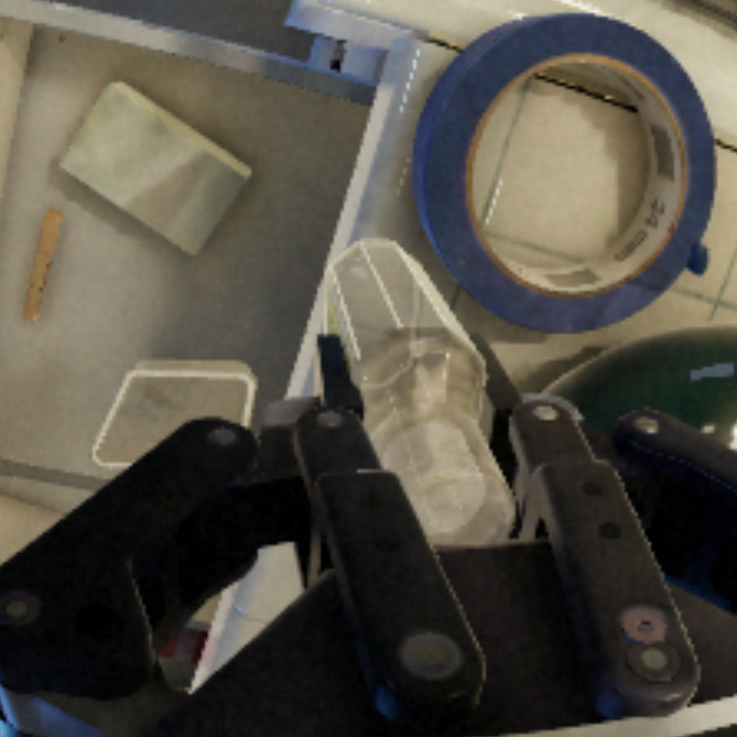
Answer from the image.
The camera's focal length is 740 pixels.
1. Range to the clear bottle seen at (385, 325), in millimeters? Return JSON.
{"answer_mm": 148}
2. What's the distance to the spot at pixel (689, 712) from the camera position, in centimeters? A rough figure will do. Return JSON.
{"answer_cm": 7}
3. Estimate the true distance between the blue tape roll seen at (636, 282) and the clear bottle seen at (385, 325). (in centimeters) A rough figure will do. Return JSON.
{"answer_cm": 14}
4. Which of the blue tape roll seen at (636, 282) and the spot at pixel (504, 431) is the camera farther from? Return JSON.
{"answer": "blue tape roll seen at (636, 282)"}
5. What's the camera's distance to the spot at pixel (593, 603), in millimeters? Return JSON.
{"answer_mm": 83}
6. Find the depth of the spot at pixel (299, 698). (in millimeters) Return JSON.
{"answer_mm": 75}
